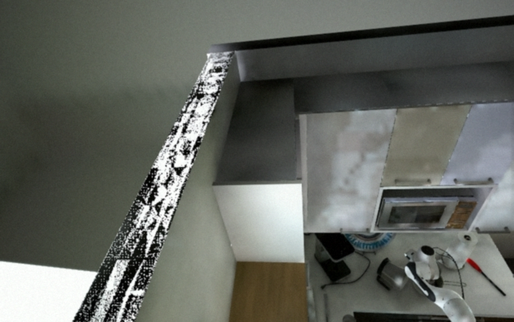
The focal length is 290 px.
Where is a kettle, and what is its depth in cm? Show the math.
Position in the image: (398, 280)
Edges: (384, 287), (398, 264)
Span in the image = sqrt((398 - 384)^2 + (287 - 264)^2) = 27 px
Actual span: about 18.6 cm
Distance = focal length * actual span / span in the image = 290 * 18.6 / 27 = 199.8 cm
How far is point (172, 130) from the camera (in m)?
1.036
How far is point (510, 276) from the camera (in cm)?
204.5
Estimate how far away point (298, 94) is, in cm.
146.8
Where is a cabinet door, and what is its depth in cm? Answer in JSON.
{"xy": [485, 125], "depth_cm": 129.0}
